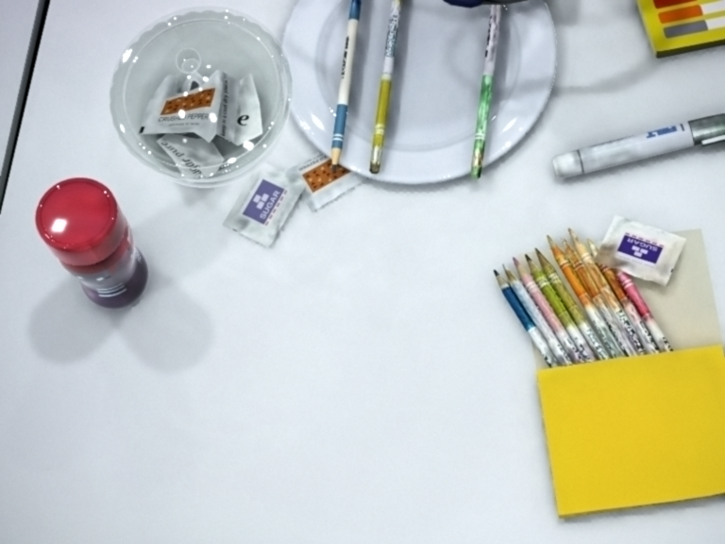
3D dist the clear round container at (235, 74) to the green pencil at (476, 171): 0.17 m
3D dist the sugar packet at (656, 249) to the slender writing implement at (602, 327): 0.06 m
3D dist pixel (707, 88) to pixel (425, 246): 0.22 m
3D dist pixel (304, 174) to pixel (389, 425): 0.19 m
3D dist pixel (79, 100) to pixel (579, 331): 0.39 m
the sugar packet at (656, 249) camera range: 1.44 m
the clear round container at (235, 74) depth value: 1.43 m
